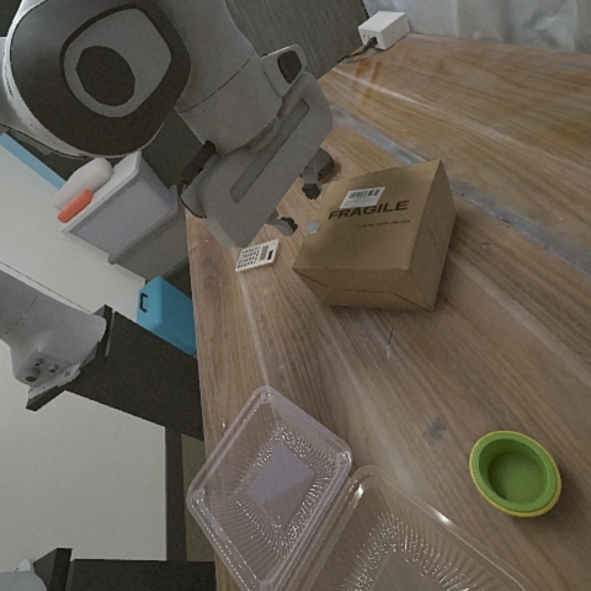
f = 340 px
The span of the brown cardboard packing box seen at (357, 253) from edge to edge is 16 centimeters.
Ranking the white calculator seen at (271, 248) and the white power box seen at (392, 31) by depth, the farther comes out as the white power box.
The brown cardboard packing box seen at (357, 253) appears at a camera distance of 37 centimeters.
In this image, the depth of the small green cup seen at (533, 488) is roughly 25 centimeters.
